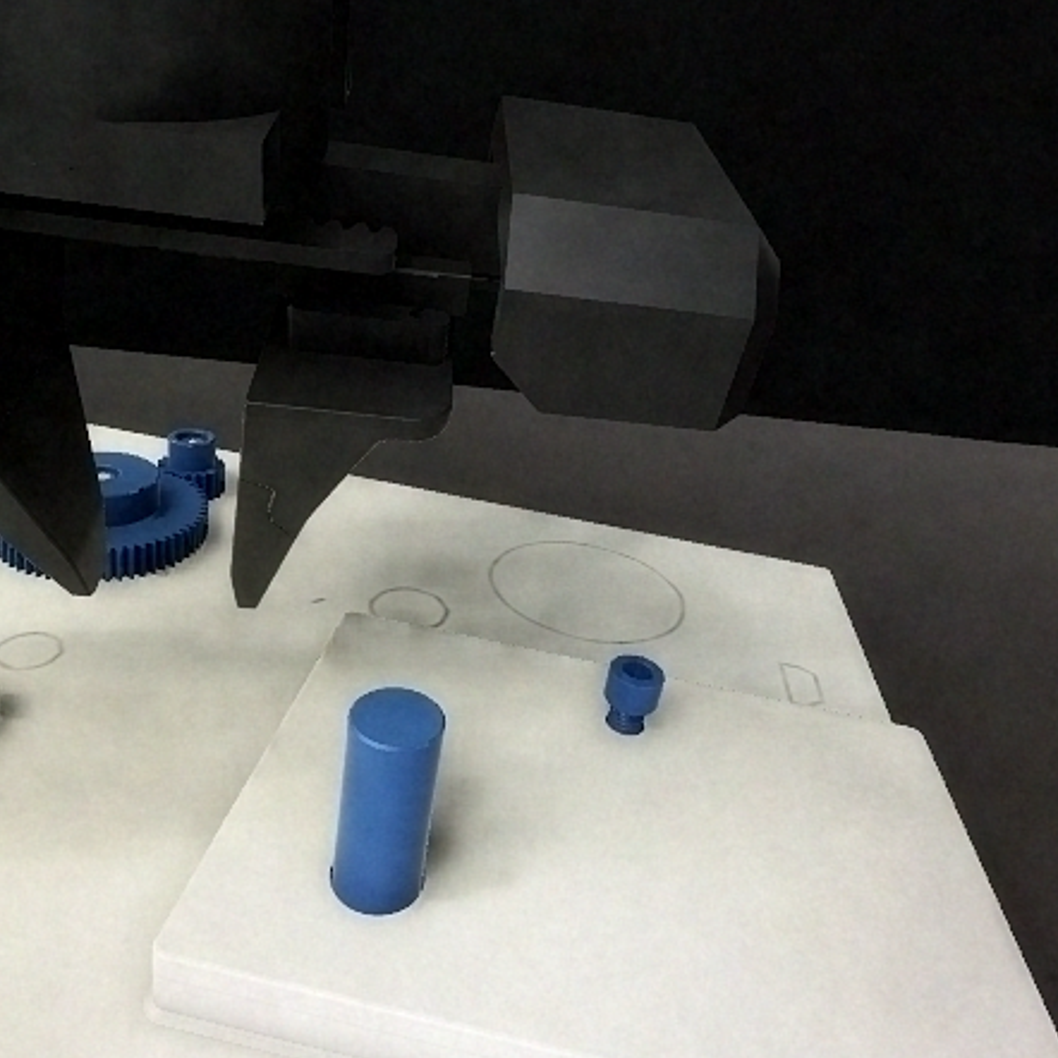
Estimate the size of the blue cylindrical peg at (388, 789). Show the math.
Physical span ≈ 3.9 cm
Edge pixels: (374, 916), (400, 687)
Span in pixels = sqrt((400 - 374)^2 + (916 - 687)^2) = 230 px
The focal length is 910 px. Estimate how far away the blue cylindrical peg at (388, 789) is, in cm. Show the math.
Depth = focal length * physical span / span in pixels = 910 * 3.9 / 230 = 15.4 cm
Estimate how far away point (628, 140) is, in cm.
14.2
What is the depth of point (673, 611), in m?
0.29
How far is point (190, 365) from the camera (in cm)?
45.9
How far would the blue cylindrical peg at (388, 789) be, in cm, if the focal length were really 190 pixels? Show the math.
Depth = focal length * physical span / span in pixels = 190 * 3.9 / 230 = 3.2 cm
